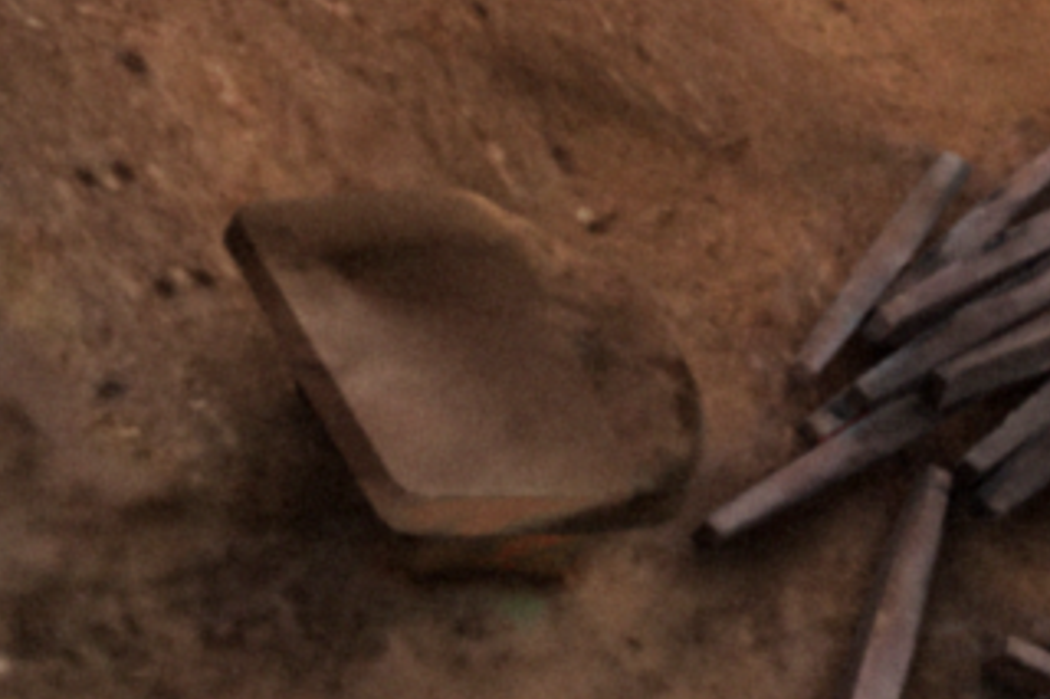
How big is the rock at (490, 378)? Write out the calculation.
Actual span ~ 15.1 cm
Edge pixels: (397, 191), (578, 554)
Apparent span = sqrt((578 - 397)**2 + (554 - 191)**2) = 406 px
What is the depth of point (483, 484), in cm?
32.2
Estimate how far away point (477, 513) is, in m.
0.324
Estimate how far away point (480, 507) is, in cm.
32.3
